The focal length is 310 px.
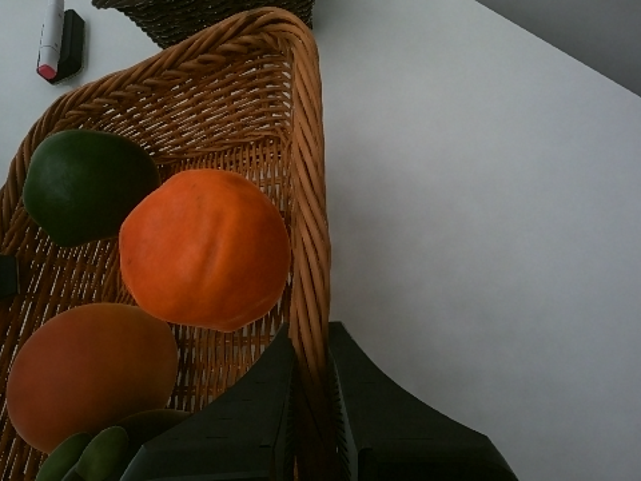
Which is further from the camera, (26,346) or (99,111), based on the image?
(99,111)

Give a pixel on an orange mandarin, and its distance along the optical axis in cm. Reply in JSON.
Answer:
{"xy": [226, 229], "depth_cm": 11.0}

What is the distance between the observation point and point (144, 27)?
0.26m

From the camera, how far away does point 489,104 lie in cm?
24.3

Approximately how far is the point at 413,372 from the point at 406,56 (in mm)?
258

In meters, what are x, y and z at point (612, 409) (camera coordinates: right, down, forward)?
(0.152, 0.088, 0.166)

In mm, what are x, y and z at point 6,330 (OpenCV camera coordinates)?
(-169, 48, 160)

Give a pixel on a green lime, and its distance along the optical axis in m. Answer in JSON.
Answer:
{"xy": [74, 178], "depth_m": 0.156}

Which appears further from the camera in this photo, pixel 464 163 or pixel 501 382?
pixel 464 163

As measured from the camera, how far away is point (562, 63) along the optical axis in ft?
0.79

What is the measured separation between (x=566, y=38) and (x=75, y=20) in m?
0.55

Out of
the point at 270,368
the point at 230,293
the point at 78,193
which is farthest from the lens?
the point at 78,193

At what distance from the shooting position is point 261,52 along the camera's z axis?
16.5cm

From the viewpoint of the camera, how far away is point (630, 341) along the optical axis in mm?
175

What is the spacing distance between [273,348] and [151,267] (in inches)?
2.28

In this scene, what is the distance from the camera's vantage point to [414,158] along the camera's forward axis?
0.24m

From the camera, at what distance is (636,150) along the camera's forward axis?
209 mm

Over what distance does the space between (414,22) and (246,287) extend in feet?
0.99

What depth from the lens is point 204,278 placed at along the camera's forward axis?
109 mm

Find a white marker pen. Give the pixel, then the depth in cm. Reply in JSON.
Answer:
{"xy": [54, 34], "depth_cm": 36.4}
